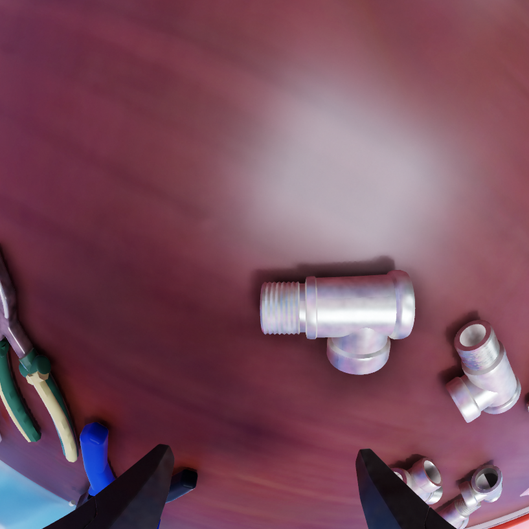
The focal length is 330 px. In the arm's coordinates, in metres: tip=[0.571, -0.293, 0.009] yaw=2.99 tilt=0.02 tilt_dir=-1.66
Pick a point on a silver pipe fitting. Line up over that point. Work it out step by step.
Silver pipe fitting: at (341, 315)
Spot straight below the gripper: (267, 372)
Gap right in the picture ≈ 0.026 m
Gap up in the picture ≈ 0.046 m
Picture right, in the arm's axes = (cos(yaw), sin(yaw)) = (cos(2.99), sin(2.99)) = (-0.989, 0.151)
Picture up, in the arm's axes = (-sin(yaw), cos(yaw)) = (-0.151, -0.989)
Move = gap right × picture right + gap up × picture up = 0.026 × (-0.989, 0.151) + 0.046 × (-0.151, -0.989) = (-0.033, -0.042) m
Goal = tip + move = (0.571, -0.293) + (-0.033, -0.042) = (0.538, -0.335) m
Length of the move = √((-0.033)² + (-0.042)²) = 0.053 m
Already lined up (within 0.02 m)? 0.053 ≥ 0.02, so no
